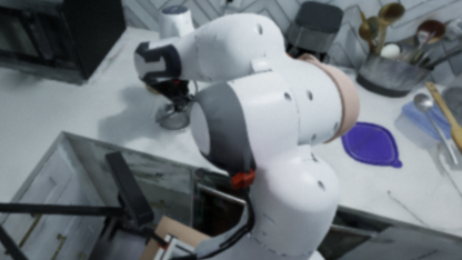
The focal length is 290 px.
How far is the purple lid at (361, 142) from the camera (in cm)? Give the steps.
Physical size ≈ 17.8 cm
Opposite edges: (341, 140), (397, 147)
Size in the image = √((397 - 341)² + (147 - 140)²) = 56 px
Depth = focal length · physical size / size in the image = 290 · 17.8 / 56 = 92.2 cm
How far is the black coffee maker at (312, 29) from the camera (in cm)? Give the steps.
Physical size ≈ 14.0 cm
Opposite edges: (293, 23), (335, 37)
Size in the image = √((335 - 293)² + (37 - 23)²) = 44 px
Depth = focal length · physical size / size in the image = 290 · 14.0 / 44 = 92.3 cm
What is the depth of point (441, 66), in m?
1.055
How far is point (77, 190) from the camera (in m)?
1.196
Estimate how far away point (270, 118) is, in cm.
31.4
